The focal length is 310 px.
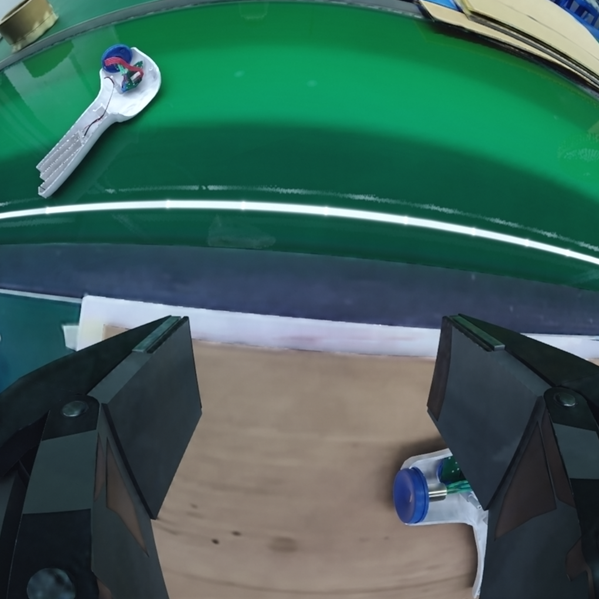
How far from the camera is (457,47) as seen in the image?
0.732 ft

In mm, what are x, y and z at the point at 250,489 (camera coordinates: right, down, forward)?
(-26, 101, 142)

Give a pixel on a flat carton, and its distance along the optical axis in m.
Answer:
(444, 13), 0.215 m

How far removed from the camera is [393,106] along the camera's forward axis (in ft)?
0.67

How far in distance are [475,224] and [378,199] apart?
0.242 feet

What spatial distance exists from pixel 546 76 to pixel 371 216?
35.9 centimetres

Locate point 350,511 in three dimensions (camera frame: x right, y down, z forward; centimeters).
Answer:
(2.8, 11.7, 14.0)

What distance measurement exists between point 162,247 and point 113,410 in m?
0.15

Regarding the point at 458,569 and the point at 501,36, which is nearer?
the point at 458,569

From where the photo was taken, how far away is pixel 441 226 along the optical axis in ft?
0.61

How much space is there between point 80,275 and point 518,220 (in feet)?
1.03

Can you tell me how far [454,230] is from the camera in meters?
0.19

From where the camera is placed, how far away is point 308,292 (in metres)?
0.17

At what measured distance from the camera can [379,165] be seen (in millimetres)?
193

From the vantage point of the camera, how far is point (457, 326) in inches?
2.46

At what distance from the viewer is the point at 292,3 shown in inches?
8.98

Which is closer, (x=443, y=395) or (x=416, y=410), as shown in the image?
(x=443, y=395)

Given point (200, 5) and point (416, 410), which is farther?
point (200, 5)
